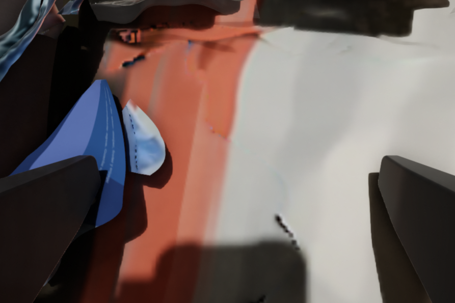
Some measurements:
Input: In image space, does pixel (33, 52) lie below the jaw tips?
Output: no
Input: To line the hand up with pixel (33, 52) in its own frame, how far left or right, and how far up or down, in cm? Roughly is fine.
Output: 8 cm left and 3 cm up
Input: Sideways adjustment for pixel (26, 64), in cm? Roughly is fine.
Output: 8 cm left
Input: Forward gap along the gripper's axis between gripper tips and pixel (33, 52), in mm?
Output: 43 mm
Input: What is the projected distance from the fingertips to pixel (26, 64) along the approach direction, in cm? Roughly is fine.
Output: 4 cm
